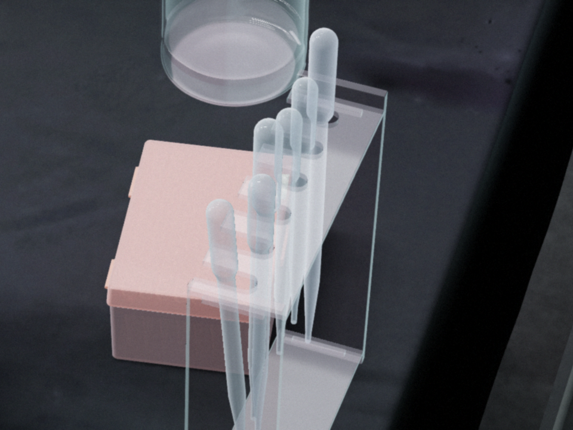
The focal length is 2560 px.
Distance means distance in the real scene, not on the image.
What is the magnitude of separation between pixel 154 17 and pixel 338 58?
11.6cm

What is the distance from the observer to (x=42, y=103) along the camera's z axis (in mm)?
1486

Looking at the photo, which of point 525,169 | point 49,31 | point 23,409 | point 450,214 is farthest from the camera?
point 525,169

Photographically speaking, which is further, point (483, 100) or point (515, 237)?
point (515, 237)

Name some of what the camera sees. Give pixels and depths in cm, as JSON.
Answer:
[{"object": "translucent tube", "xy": [228, 270], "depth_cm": 113.0}]

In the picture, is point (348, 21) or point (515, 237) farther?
point (515, 237)

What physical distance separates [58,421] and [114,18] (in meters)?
0.32

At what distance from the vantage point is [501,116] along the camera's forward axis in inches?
58.72

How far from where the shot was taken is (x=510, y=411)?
231.1cm

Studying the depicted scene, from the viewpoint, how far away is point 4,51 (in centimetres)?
151.8

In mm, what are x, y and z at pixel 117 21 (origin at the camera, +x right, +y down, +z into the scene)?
(-102, -117, 1540)

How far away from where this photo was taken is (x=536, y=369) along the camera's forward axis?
2.35 m

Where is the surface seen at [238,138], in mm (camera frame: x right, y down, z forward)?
(-28, -44, 1469)

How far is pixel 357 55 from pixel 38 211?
227mm

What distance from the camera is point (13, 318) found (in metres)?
1.36

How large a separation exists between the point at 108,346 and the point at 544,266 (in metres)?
1.14

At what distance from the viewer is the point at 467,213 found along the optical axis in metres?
1.43

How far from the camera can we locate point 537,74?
63.78 inches
